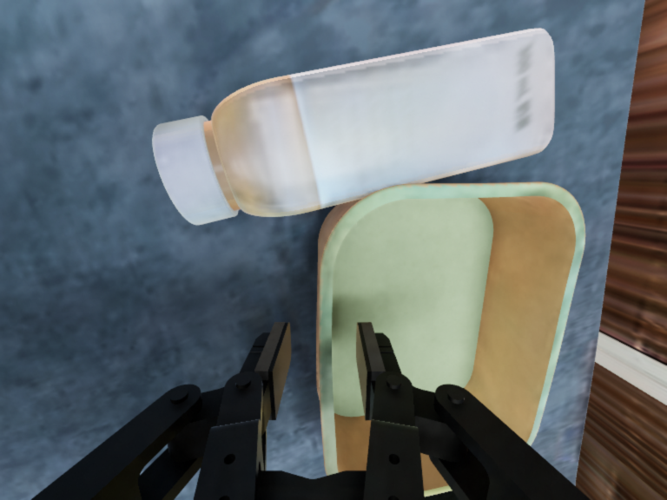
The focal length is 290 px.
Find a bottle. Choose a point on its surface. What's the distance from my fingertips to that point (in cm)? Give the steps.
Where the fingertips would meet: at (323, 346), depth: about 13.5 cm
Bottle: at (428, 95), depth: about 10.3 cm
Ahead = object depth - fingertip depth = 10.3 - 13.5 = -3.2 cm
Right of the fingertips: about 3.9 cm
Down from the fingertips: about -10.1 cm
Straight-line distance = sqrt(ahead^2 + right^2 + down^2) = sqrt((-3.2)^2 + 3.9^2 + (-10.1)^2) = 11.3 cm
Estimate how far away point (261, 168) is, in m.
0.099
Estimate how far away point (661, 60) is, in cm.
35.0
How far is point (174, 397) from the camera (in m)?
0.087
